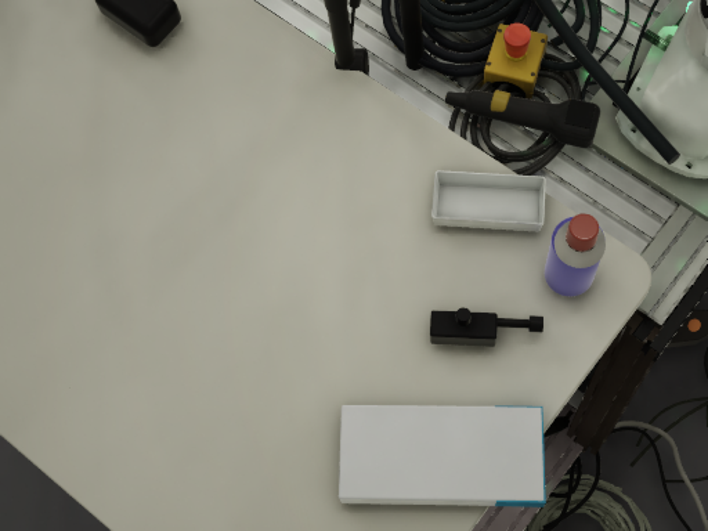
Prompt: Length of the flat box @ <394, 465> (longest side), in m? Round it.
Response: Looks like 0.2 m.

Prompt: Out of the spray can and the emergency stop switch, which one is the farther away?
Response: It's the emergency stop switch.

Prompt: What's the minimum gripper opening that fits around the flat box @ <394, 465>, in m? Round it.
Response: Best guess: 0.1 m.

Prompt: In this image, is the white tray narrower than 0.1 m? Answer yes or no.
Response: Yes.

